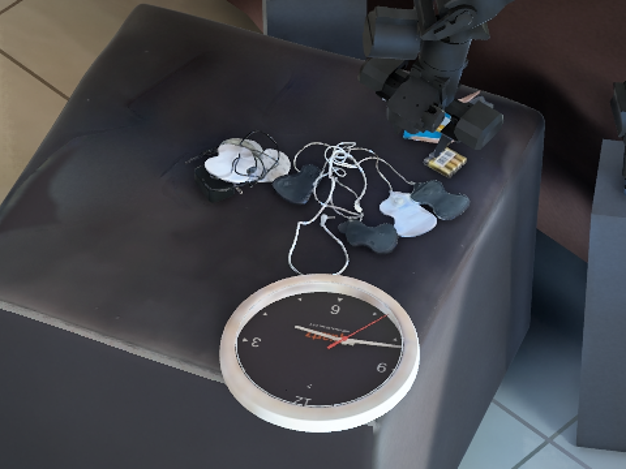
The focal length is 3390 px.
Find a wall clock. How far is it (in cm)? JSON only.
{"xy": [347, 331], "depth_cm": 420.4}
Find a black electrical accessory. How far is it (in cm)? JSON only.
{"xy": [211, 192], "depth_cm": 440.8}
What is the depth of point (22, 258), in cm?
436.8
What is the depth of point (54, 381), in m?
4.371
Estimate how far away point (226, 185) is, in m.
4.414
